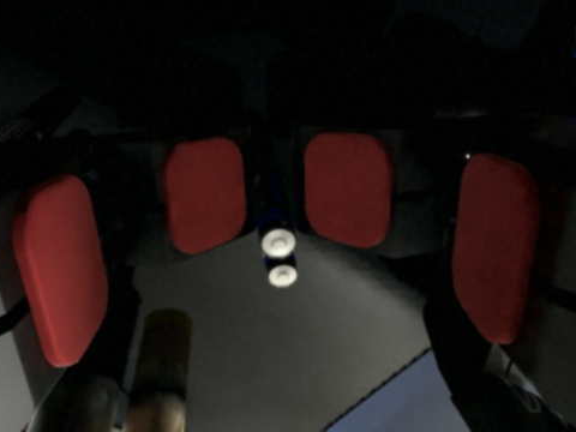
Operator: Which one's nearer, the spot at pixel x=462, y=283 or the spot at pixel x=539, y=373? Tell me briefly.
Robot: It looks like the spot at pixel x=539, y=373 is nearer.
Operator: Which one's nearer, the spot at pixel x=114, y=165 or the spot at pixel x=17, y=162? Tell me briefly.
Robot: It looks like the spot at pixel x=17, y=162 is nearer.
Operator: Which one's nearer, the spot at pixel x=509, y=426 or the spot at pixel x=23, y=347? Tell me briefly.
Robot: It looks like the spot at pixel x=23, y=347 is nearer.
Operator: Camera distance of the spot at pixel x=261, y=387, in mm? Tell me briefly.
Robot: The depth is 285 mm.
